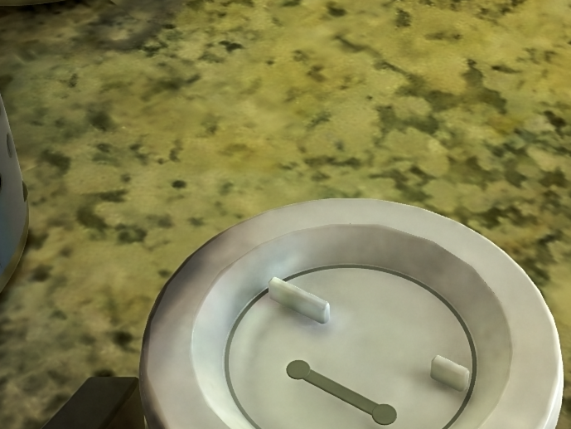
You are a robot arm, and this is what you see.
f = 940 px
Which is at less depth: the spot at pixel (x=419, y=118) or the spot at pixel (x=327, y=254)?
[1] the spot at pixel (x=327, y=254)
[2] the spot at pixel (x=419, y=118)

[1]

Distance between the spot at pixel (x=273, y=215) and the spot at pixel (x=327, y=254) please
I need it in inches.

0.3 inches

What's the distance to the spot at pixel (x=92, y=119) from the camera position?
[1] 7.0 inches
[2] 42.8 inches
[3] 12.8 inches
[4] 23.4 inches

[3]

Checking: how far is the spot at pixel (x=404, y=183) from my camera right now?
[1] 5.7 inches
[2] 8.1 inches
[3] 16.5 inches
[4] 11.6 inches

[4]

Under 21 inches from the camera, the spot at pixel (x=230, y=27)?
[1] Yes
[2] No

[1]

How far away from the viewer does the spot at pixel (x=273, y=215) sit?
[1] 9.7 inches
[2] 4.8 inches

[2]

